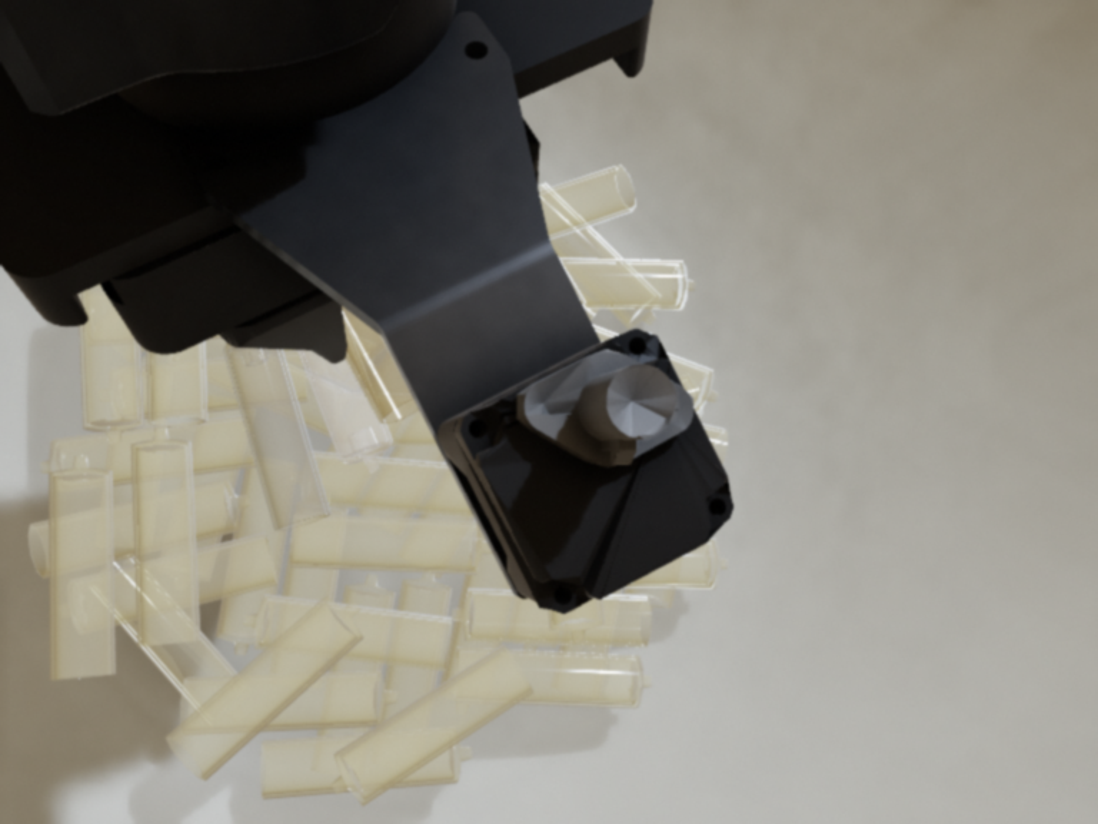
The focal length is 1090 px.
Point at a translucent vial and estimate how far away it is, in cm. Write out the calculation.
Pixel: (671, 292)
Opposite edges: (626, 308), (627, 259)
Size in pixels = √((627 - 626)² + (308 - 259)²) = 49 px
Physical size ≈ 1.4 cm
Distance = focal length · physical size / size in pixels = 1090 · 1.4 / 49 = 31.1 cm
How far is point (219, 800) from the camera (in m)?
0.280
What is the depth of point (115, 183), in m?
0.149
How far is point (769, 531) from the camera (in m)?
0.314
